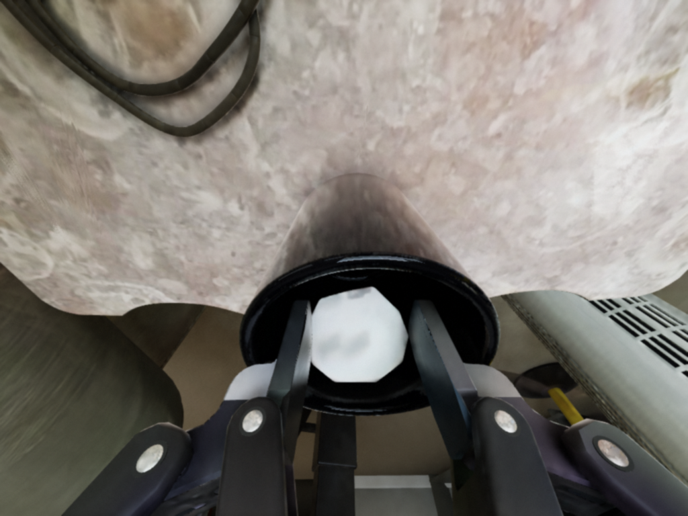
1. find the forward offset of the electrical cord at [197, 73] from the fingertips along the gripper's axis
Answer in cm. Digits only.
6.2
2. Should the TCP slide left or right to align with the electrical cord?
left
